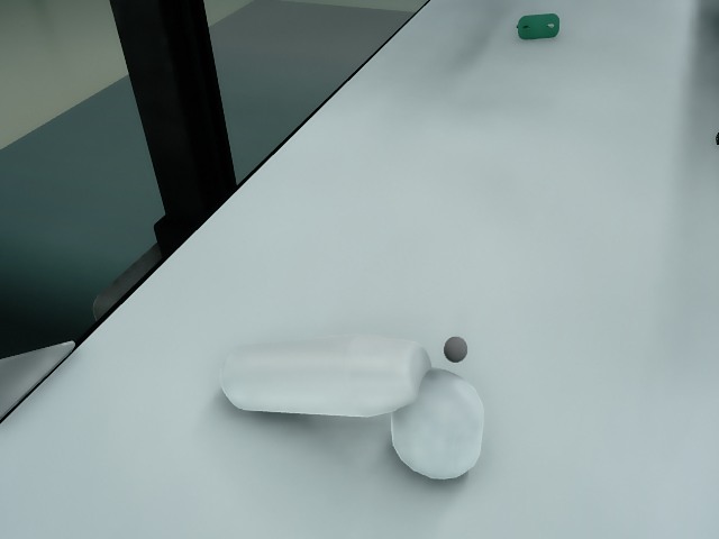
Tell me the distance from the camera to pixel x=52, y=359. Round it.
Around 34 centimetres.
What's the depth of pixel x=236, y=352 in this frame? Round it.
The depth is 31 centimetres.
What's the extra depth of pixel x=196, y=38 beyond the grey pointed sheet @ x=14, y=378? Round it.
Looks like 78 centimetres.
How far is pixel x=376, y=380 from me, looking through this camera? Round it.
About 26 centimetres from the camera.
I need to know which is nearer the camera, pixel x=154, y=75 or pixel x=460, y=381.
I'd say pixel x=460, y=381.
